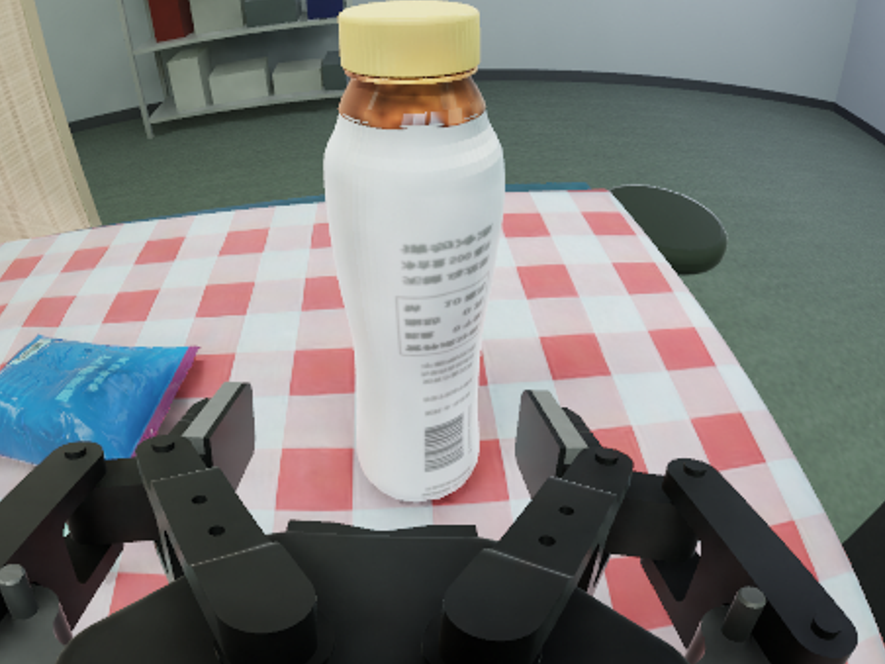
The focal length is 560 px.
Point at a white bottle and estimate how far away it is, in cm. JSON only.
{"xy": [441, 245], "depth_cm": 16.7}
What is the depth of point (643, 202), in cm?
105.2
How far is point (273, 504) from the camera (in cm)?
27.7
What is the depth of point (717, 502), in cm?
8.7
